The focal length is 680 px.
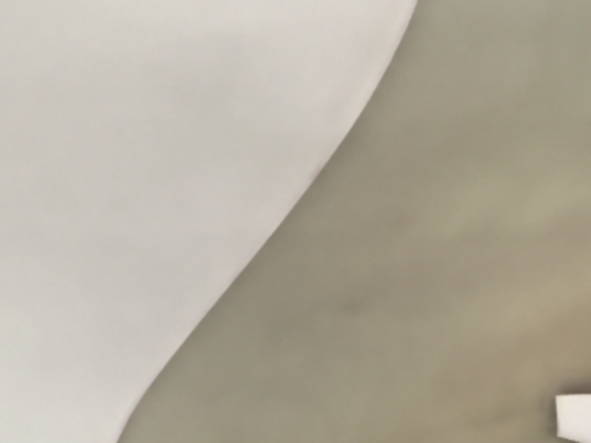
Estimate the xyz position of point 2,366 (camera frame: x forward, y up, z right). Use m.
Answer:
(0.238, -0.052, -0.105)

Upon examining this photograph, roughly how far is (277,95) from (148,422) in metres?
0.135

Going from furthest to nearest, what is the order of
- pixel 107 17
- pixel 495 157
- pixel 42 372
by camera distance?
pixel 42 372, pixel 495 157, pixel 107 17

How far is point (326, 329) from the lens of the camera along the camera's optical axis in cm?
23.8

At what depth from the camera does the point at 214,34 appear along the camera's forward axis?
193 millimetres

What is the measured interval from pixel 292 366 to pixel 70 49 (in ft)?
0.427

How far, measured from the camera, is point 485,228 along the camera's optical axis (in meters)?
0.223

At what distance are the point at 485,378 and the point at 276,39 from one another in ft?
0.471

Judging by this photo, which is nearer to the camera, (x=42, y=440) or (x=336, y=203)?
(x=336, y=203)

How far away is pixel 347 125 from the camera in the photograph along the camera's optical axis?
205 millimetres

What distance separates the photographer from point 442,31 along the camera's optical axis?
197 millimetres

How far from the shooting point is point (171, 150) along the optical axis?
0.677 ft

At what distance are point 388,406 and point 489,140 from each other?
106 millimetres

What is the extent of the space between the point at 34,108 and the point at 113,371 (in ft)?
0.317

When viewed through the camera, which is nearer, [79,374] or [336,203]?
[336,203]

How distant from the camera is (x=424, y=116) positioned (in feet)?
0.678

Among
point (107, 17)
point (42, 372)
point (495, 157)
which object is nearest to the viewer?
point (107, 17)

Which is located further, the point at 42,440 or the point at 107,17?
the point at 42,440

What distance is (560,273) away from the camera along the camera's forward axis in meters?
0.231

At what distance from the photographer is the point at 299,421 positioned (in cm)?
25.5

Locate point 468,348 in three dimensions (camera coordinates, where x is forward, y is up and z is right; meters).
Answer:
(0.243, -0.046, 0.062)

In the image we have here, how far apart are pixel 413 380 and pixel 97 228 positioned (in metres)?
0.125

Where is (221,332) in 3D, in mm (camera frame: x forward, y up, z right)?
(237, -39, -26)
